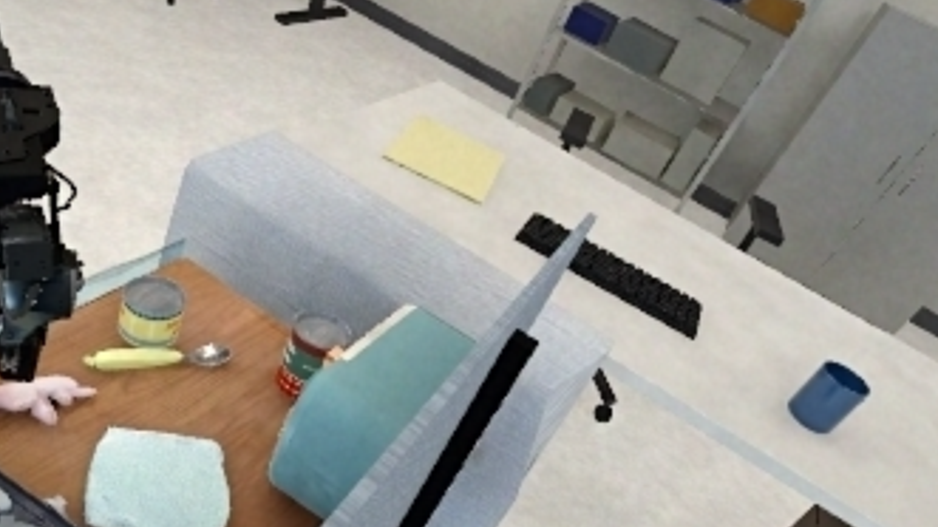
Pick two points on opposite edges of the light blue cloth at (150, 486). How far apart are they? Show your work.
Physical size ≈ 12.5 cm
Endpoints: (88, 478), (229, 498)
Size in pixels = sqrt((229 - 88)^2 + (498 - 478)^2) = 142 px
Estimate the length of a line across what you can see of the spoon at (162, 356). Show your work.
Physical size ≈ 15.4 cm
Endpoints: (85, 360), (232, 353)
Size in pixels = sqrt((232 - 85)^2 + (360 - 353)^2) = 147 px
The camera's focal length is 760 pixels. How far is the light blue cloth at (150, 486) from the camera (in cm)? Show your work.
Depth = focal length * physical size / size in pixels = 760 * 12.5 / 142 = 66.9 cm
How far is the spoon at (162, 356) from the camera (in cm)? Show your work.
Depth = focal length * physical size / size in pixels = 760 * 15.4 / 147 = 79.6 cm
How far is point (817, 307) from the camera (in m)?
1.652
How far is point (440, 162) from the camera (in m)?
1.507
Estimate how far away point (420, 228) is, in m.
1.010
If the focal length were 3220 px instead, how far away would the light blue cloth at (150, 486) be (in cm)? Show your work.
Depth = focal length * physical size / size in pixels = 3220 * 12.5 / 142 = 283.5 cm
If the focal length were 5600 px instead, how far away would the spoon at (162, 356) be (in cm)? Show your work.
Depth = focal length * physical size / size in pixels = 5600 * 15.4 / 147 = 586.7 cm
